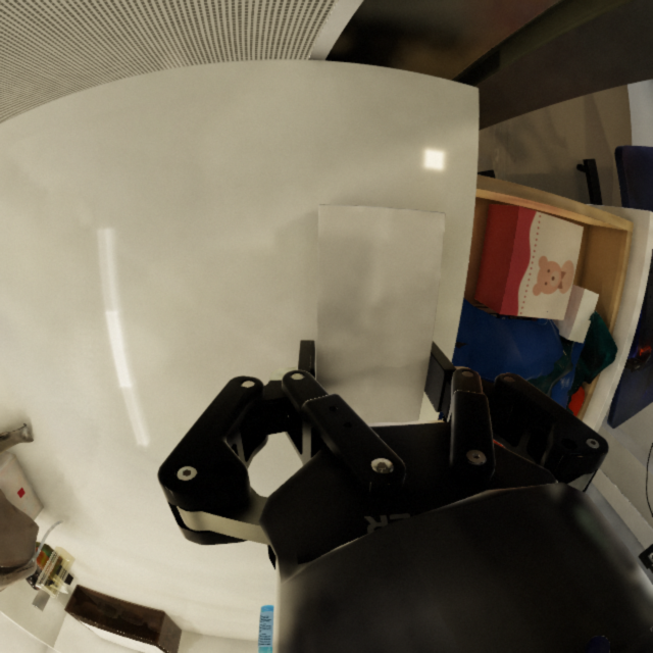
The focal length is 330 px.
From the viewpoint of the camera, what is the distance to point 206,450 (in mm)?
80

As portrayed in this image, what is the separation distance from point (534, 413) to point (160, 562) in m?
0.44

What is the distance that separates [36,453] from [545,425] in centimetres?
43.2

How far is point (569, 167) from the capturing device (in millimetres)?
1008

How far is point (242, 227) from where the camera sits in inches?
7.12

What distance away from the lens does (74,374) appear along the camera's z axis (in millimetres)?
207

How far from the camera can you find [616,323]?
1.150ft

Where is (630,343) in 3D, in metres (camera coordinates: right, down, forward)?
(0.445, 0.025, 0.332)

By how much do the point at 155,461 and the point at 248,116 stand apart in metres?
0.27

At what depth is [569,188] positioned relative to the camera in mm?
1039

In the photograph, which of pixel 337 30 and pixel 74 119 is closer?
pixel 337 30

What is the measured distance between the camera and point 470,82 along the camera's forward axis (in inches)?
7.60

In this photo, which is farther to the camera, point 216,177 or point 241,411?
point 216,177

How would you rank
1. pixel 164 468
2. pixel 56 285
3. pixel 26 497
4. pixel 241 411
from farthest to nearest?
pixel 26 497, pixel 56 285, pixel 241 411, pixel 164 468

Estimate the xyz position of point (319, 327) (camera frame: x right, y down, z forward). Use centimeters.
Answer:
(-0.3, 0.0, 14.5)

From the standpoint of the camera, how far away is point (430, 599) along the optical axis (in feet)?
0.09

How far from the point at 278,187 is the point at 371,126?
0.217 ft
